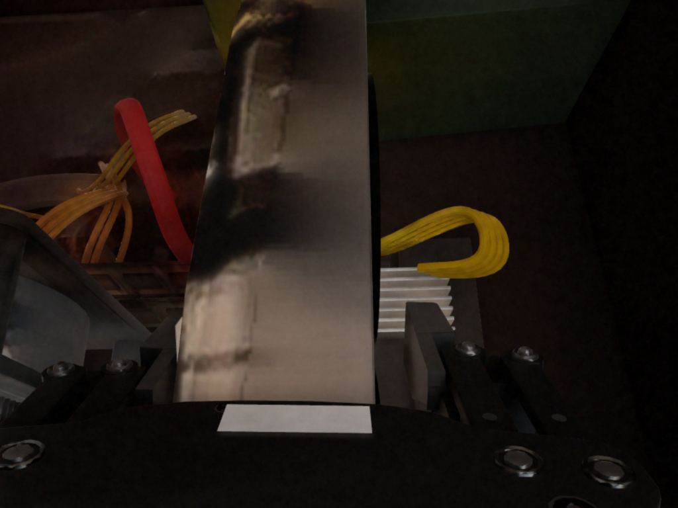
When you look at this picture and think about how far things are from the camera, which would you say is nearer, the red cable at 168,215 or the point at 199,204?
Pretty sure it's the red cable at 168,215.
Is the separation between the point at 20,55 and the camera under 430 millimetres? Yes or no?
yes
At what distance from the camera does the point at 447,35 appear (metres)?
The camera is 0.225 metres from the point at 447,35.
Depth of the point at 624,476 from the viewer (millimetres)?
The point at 624,476 sits about 72 millimetres away.
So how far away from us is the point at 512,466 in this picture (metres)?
Close to 0.073 metres.
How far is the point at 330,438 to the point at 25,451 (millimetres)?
~37 millimetres
